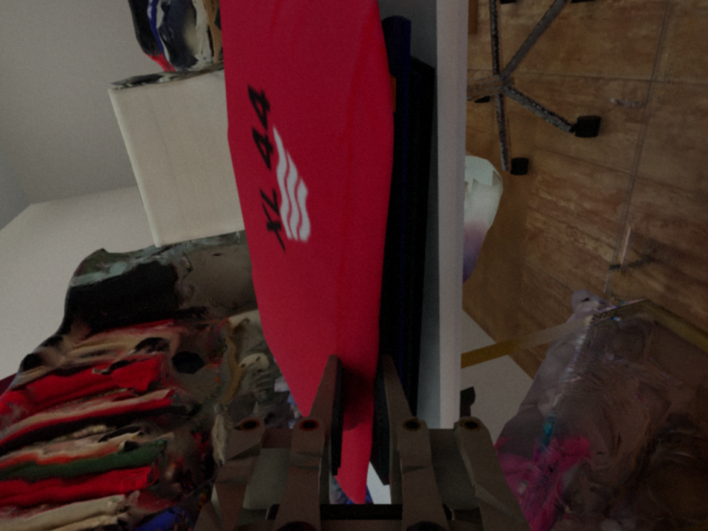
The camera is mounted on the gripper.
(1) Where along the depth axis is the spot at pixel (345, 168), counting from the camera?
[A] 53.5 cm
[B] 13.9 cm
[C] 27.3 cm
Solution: B
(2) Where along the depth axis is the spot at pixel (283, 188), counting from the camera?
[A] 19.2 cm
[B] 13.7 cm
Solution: A
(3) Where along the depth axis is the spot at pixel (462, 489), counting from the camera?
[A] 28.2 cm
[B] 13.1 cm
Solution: B
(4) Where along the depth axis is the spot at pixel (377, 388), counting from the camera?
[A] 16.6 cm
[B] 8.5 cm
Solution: A
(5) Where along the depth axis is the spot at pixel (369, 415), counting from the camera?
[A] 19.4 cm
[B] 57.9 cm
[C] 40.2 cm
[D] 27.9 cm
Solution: A
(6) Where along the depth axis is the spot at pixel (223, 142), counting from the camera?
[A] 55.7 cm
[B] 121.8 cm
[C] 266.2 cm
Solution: B
